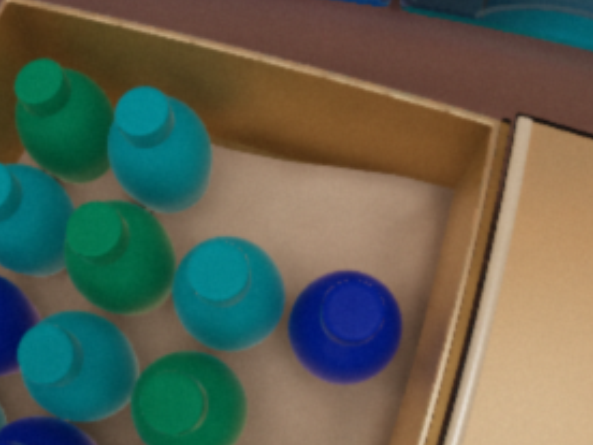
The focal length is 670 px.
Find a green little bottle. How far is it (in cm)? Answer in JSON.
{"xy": [132, 269], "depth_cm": 14.7}
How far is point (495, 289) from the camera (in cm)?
12.5
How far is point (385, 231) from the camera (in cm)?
18.2
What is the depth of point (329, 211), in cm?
18.4
